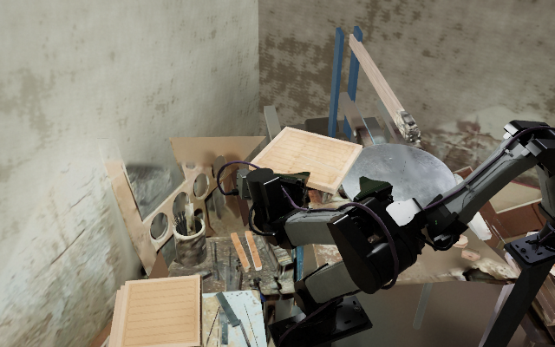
Q: How far is the wooden board at pixel (299,153) from where the picture was taken? Tell me briefly.
A: Maybe 1.29m.
Q: How far is point (319,181) from where the picture was taken? Tell me briefly.
A: Maybe 1.18m.
Q: How far is point (546,241) from where the picture was taken? Tell me briefly.
A: Maybe 1.23m.
Q: How far is point (342,158) from where the picture was taken? Tell me briefly.
A: Maybe 1.28m.
Q: How far is point (510,200) from where the picture was taken? Tell me briefly.
A: Maybe 2.47m.
Q: How far is point (519,294) from where the picture was taken? Tell me briefly.
A: Maybe 1.39m.
Q: Determine whether point (525,231) or point (327,277) is closer to the camera. Tell me briefly.
A: The nearer one is point (327,277).
